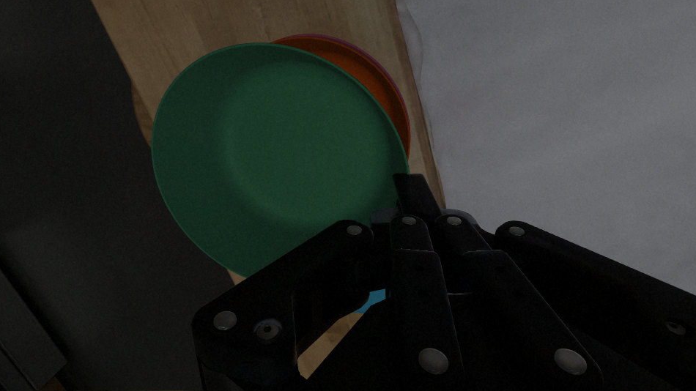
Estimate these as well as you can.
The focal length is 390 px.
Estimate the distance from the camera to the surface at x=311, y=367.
roughly 41.1 cm
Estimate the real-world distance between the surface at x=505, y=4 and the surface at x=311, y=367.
roughly 36.9 cm
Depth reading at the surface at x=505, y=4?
roughly 23.5 cm
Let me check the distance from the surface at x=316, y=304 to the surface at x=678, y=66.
roughly 26.2 cm
